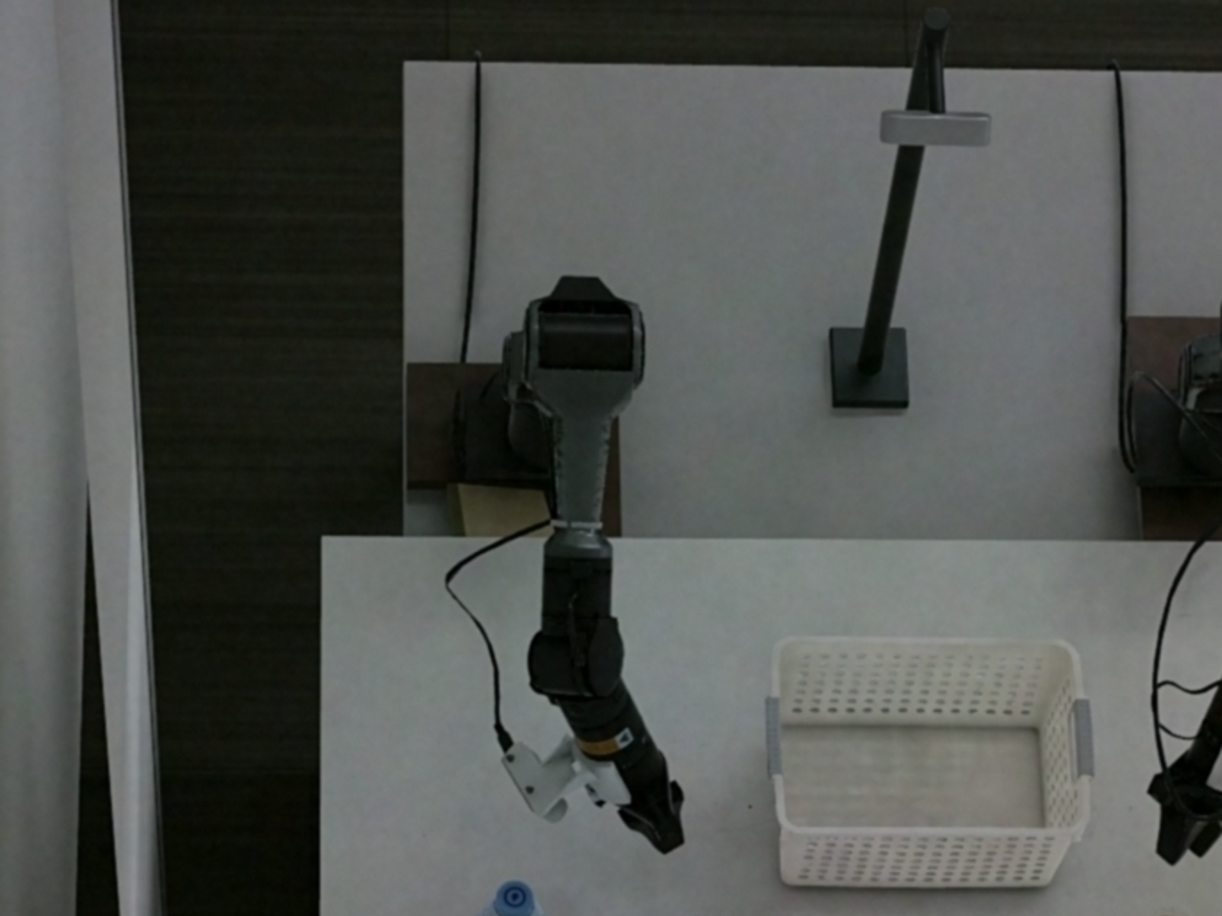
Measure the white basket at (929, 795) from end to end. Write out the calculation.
True span ~ 27.4 cm
Endpoints: (767, 761), (1093, 761)
Apparent span = 1093 - 767 = 326 px
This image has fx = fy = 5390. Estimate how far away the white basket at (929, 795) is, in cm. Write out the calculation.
Depth = focal length * true span / apparent span = 5390 * 27.4 / 326 = 453.0 cm
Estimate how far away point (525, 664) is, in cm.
468.4
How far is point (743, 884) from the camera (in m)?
4.60
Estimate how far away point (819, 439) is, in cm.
485.3
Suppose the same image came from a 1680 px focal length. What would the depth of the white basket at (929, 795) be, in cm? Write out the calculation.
Depth = focal length * true span / apparent span = 1680 * 27.4 / 326 = 141.2 cm
